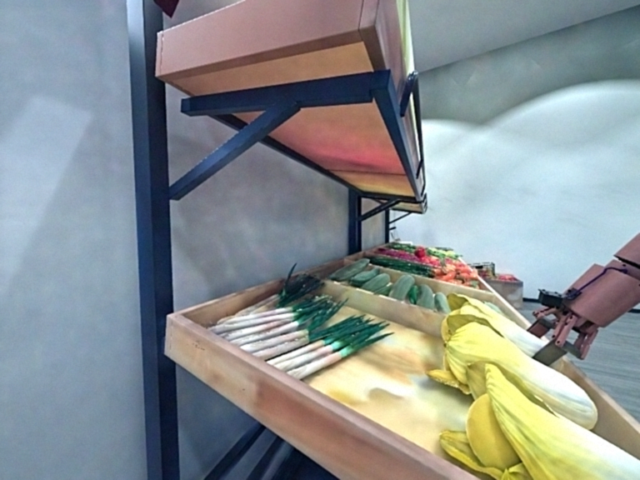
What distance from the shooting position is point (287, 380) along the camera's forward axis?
251mm

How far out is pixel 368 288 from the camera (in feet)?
2.295

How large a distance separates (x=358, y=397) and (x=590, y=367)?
2094mm

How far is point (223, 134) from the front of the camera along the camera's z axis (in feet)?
1.823

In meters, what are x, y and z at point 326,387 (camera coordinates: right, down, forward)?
(0.009, 0.219, 0.321)

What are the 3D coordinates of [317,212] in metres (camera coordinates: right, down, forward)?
(-0.010, -0.132, 1.029)

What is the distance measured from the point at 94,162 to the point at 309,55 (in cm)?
36.8

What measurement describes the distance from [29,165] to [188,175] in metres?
0.181

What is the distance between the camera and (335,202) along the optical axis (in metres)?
1.218

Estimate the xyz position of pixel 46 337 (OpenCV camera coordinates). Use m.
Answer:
(-0.379, 0.136, 0.301)

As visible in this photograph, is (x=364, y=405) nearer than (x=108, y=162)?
Yes

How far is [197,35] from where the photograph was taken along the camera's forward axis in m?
0.294

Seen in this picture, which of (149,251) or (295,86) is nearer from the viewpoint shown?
(295,86)

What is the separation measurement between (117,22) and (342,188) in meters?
1.071

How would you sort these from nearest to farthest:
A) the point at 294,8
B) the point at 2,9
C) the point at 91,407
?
1. the point at 294,8
2. the point at 2,9
3. the point at 91,407

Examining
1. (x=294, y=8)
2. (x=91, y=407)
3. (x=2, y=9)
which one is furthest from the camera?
(x=91, y=407)

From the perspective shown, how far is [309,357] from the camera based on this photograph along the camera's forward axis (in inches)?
13.72

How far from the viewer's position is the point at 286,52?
24.0 centimetres

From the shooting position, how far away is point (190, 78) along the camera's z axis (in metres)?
0.332

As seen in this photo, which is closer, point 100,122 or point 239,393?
point 239,393

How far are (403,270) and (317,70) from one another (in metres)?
0.925

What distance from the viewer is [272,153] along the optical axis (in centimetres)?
73.0

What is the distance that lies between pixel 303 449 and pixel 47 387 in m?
0.368
